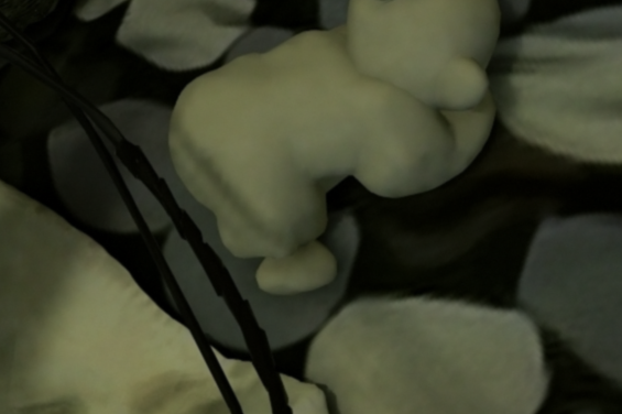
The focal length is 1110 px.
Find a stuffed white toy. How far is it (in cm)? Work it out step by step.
Pixel: (411, 29)
Edge pixels: (213, 212), (499, 23)
Span in pixels = √((499 - 213)² + (212 - 23)²) = 343 px
Real span ≈ 15.1 cm
Depth = focal length × real span / span in pixels = 1110 × 15.1 / 343 = 48.9 cm
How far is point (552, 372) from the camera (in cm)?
51.8
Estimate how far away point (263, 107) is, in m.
0.483
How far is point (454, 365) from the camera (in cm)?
51.9
